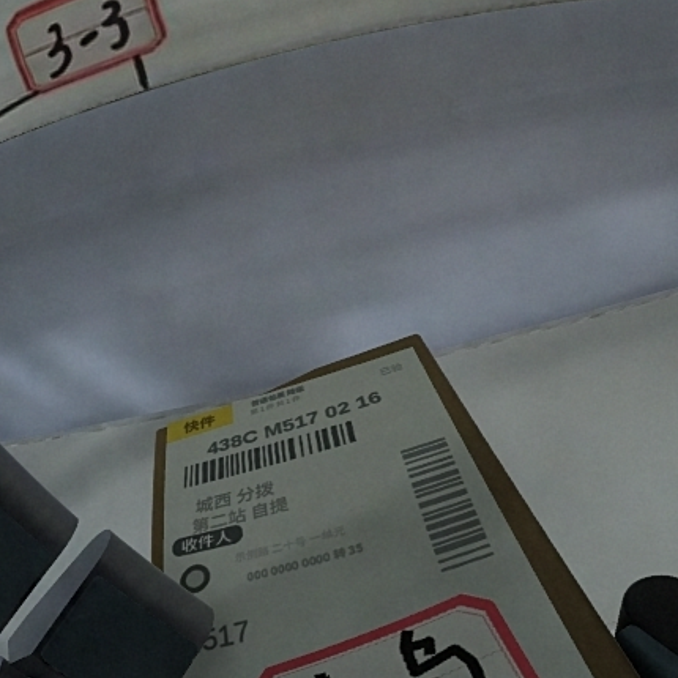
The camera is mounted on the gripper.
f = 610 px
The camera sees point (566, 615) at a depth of 92 mm.
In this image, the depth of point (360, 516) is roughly 125 mm.
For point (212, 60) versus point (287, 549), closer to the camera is point (287, 549).
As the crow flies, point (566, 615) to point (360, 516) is 48 mm.
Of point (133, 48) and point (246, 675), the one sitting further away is point (133, 48).
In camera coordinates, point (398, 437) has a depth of 141 mm.
